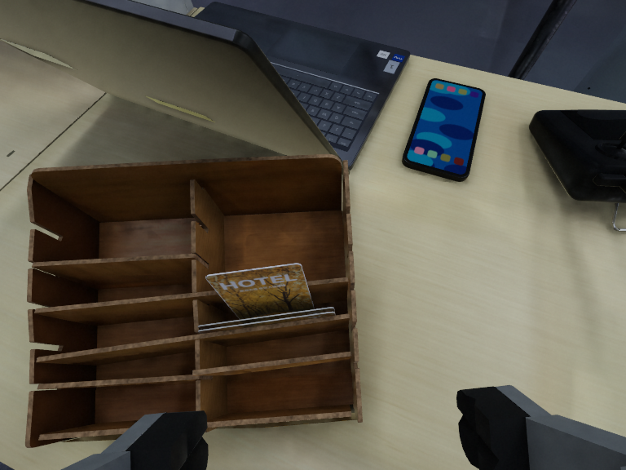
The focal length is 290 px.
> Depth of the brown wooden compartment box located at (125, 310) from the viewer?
208 millimeters
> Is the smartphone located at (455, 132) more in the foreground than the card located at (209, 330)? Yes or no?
no
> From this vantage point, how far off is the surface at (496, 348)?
243 millimeters
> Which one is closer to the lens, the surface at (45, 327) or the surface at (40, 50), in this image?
the surface at (45, 327)
